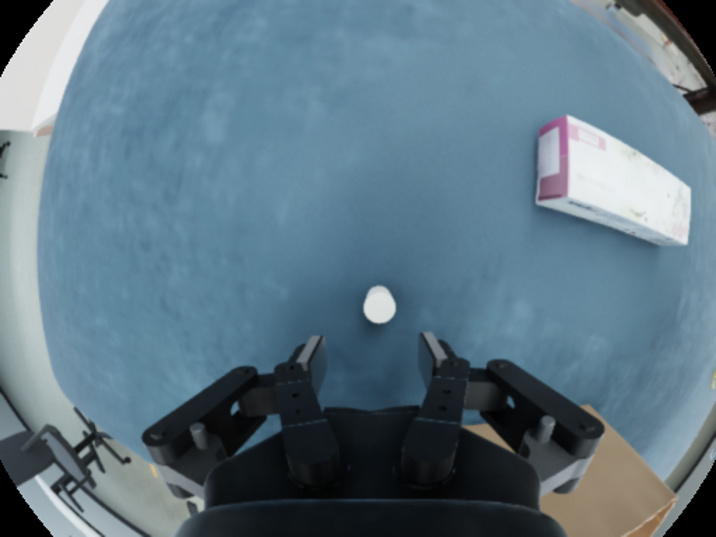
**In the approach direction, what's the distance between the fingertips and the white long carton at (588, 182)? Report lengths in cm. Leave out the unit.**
0.7

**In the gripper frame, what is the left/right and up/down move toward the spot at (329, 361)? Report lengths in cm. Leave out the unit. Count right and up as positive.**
[-3.3, -3.4]

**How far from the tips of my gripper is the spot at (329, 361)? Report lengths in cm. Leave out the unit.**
7.2

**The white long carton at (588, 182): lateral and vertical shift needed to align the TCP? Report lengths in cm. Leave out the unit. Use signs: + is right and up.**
[+14.5, +10.4]

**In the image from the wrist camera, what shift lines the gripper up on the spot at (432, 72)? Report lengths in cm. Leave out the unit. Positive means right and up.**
[+4.6, +19.0]

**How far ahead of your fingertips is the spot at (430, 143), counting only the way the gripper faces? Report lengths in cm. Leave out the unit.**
5.1

